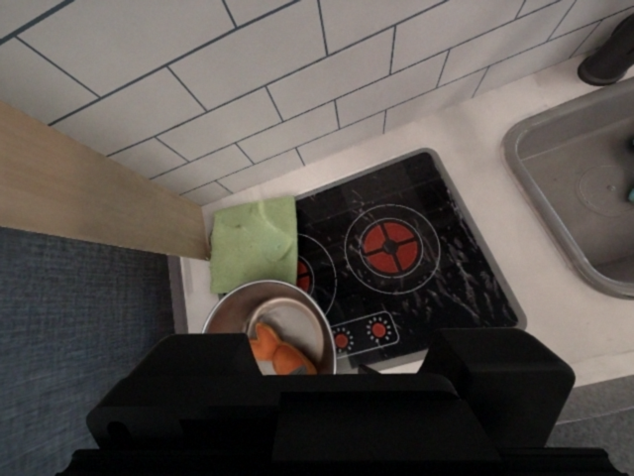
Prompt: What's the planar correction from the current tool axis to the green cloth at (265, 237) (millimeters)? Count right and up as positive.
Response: (-69, +48)

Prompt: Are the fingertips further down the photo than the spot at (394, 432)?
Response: no

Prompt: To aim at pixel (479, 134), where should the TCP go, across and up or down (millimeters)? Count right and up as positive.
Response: (+160, +156)

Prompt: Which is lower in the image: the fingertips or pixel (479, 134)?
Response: the fingertips

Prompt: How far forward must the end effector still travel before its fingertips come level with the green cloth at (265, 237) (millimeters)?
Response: 125

